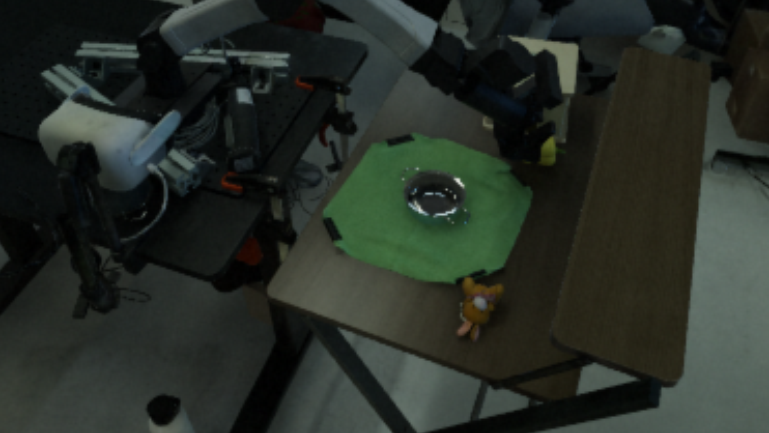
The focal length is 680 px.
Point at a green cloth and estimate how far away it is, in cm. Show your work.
Pixel: (388, 235)
Endpoints: (346, 178), (516, 242)
Apparent size = sqrt((516 - 346)^2 + (242 - 178)^2) = 182 px
True size: about 29.9 cm
Distance from the camera = focal length * true size / apparent size = 680 * 29.9 / 182 = 111.7 cm
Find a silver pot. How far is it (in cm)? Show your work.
Pixel: (438, 195)
Endpoints: (404, 198), (466, 193)
Apparent size = sqrt((466 - 404)^2 + (198 - 193)^2) = 62 px
True size: about 10.2 cm
Distance from the camera = focal length * true size / apparent size = 680 * 10.2 / 62 = 111.9 cm
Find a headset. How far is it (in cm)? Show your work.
Pixel: (146, 143)
Endpoints: (43, 121), (164, 157)
Apparent size = sqrt((164 - 43)^2 + (157 - 121)^2) = 126 px
True size: about 17.3 cm
Distance from the camera = focal length * true size / apparent size = 680 * 17.3 / 126 = 93.4 cm
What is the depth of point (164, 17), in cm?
111.6
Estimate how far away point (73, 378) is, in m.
1.636
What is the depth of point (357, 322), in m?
0.955
